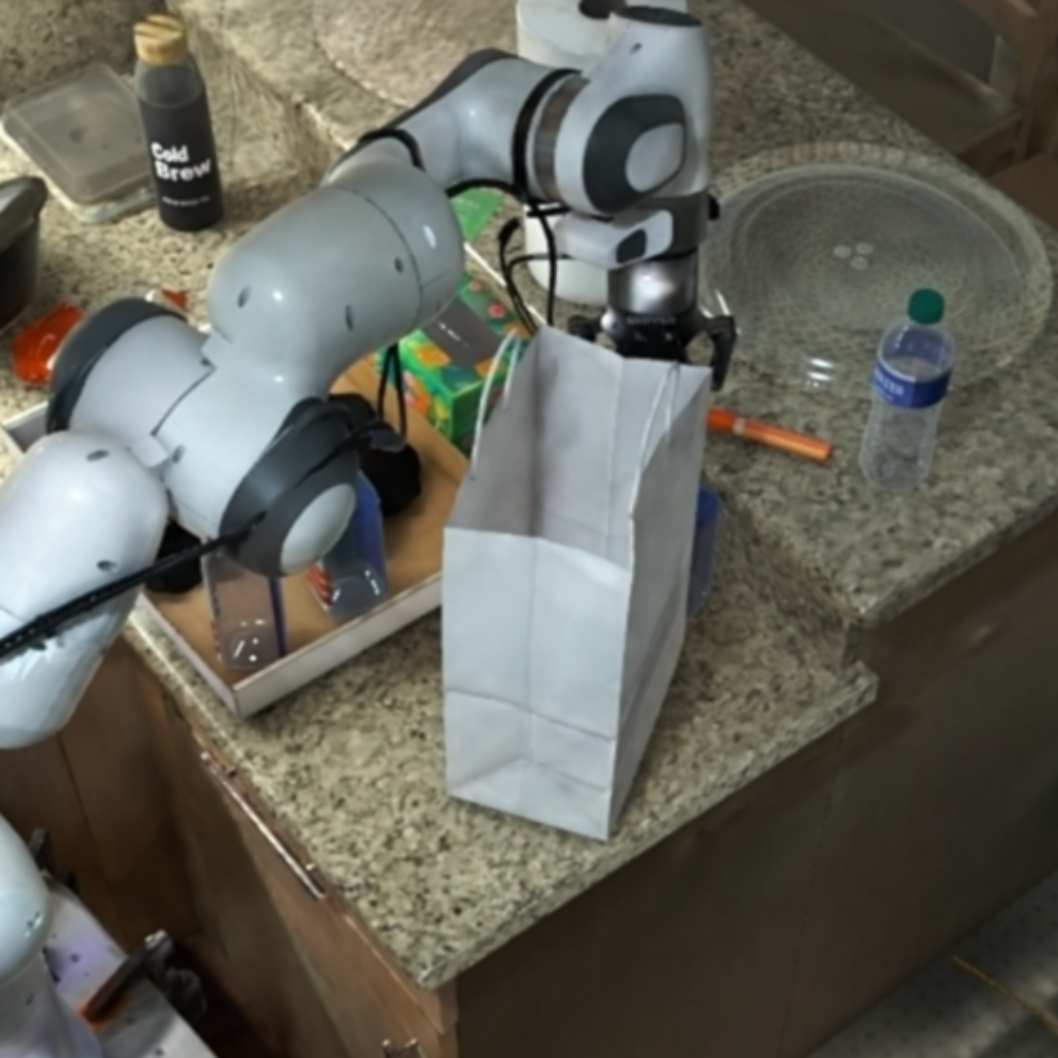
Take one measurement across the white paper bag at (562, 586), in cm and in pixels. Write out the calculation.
True size ≈ 39.2 cm
Edges: (504, 810), (623, 359)
Size in the image = √((623 − 504)² + (810 − 359)²) = 466 px
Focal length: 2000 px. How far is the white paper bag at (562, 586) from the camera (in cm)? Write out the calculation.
Distance = focal length × true size / size in the image = 2000 × 39.2 / 466 = 168.2 cm
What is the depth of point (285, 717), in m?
1.75
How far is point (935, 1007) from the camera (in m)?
2.56
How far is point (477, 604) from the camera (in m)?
1.50
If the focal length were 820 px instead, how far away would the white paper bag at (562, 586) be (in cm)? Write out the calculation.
Distance = focal length × true size / size in the image = 820 × 39.2 / 466 = 69.0 cm
